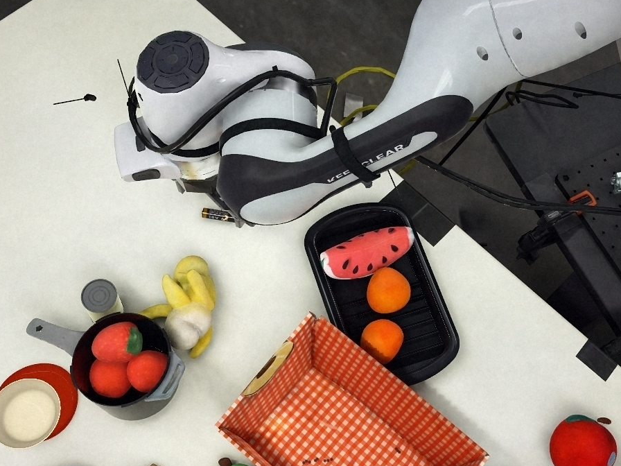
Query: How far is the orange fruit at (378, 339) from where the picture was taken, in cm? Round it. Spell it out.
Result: One hundred centimetres
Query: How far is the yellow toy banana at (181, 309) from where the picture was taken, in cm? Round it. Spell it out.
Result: One hundred centimetres
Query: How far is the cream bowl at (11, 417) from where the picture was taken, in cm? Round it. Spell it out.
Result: Ninety-eight centimetres
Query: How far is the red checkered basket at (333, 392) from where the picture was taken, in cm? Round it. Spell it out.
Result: One hundred one centimetres
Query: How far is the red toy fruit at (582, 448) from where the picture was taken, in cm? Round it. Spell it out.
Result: Ninety-four centimetres
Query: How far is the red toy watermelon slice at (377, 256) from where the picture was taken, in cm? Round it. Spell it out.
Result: One hundred five centimetres
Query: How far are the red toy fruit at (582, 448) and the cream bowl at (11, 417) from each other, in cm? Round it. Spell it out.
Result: Sixty-nine centimetres
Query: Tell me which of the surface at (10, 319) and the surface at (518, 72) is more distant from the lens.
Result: The surface at (10, 319)
